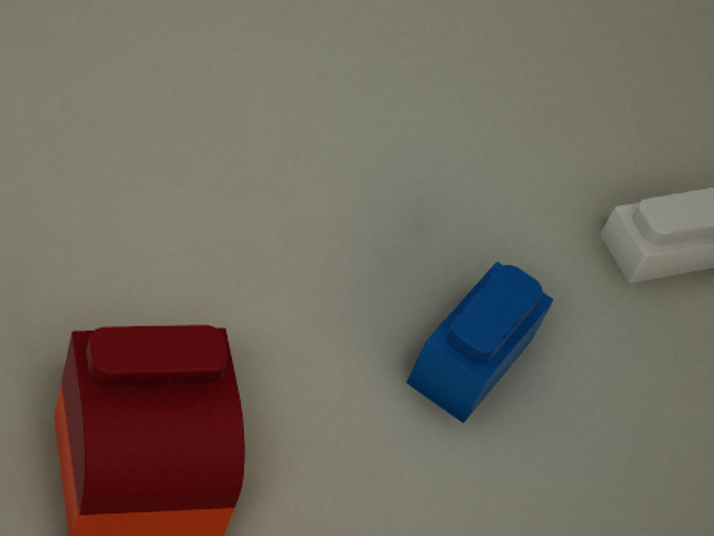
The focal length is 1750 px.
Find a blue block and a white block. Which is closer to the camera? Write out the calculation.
Blue block: pixel (494, 343), depth ~ 36.9 cm
White block: pixel (689, 240), depth ~ 41.4 cm
Comparison: 36.9 < 41.4
Closer to the camera: blue block
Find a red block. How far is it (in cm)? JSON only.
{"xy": [130, 426], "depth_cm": 32.8}
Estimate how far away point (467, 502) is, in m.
0.367
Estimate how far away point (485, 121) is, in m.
0.441
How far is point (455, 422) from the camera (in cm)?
38.0
